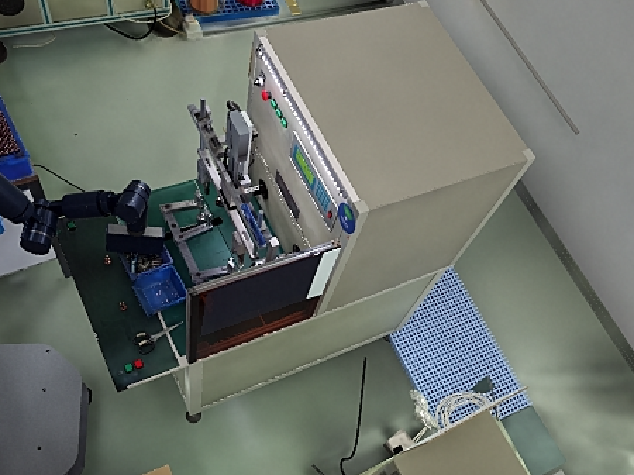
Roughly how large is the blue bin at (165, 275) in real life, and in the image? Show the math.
Real size: about 14.4 cm
Edges: (138, 299), (181, 281)
Apparent size = sqrt((181 - 138)^2 + (299 - 281)^2) = 47 px
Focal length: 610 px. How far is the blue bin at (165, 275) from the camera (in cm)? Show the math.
Depth = focal length * real size / apparent size = 610 * 14.4 / 47 = 186.9 cm
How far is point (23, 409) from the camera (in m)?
1.986
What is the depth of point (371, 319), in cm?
239.3
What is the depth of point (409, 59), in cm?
173.7
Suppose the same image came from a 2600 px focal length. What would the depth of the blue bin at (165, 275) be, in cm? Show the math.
Depth = focal length * real size / apparent size = 2600 * 14.4 / 47 = 796.6 cm
